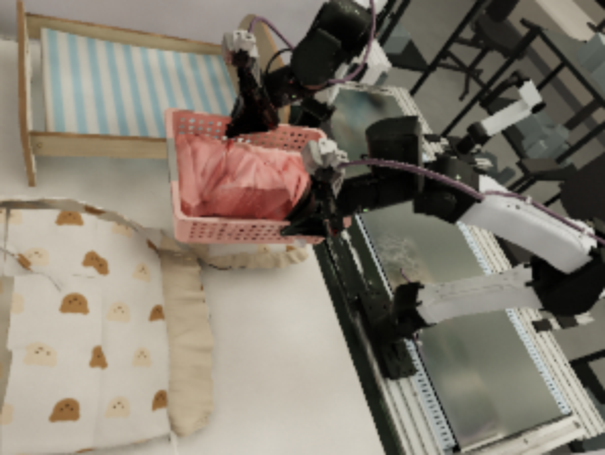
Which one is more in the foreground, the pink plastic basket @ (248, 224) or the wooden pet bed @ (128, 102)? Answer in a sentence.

When the pink plastic basket @ (248, 224) and the wooden pet bed @ (128, 102) are compared by distance to the camera, the closer is the pink plastic basket.

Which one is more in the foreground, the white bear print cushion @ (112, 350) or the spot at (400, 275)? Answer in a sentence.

When the white bear print cushion @ (112, 350) and the spot at (400, 275) are compared by distance to the camera, the closer is the white bear print cushion @ (112, 350).

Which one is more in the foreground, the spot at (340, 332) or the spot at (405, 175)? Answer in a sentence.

When the spot at (340, 332) and the spot at (405, 175) are compared by distance to the camera, the closer is the spot at (405, 175).

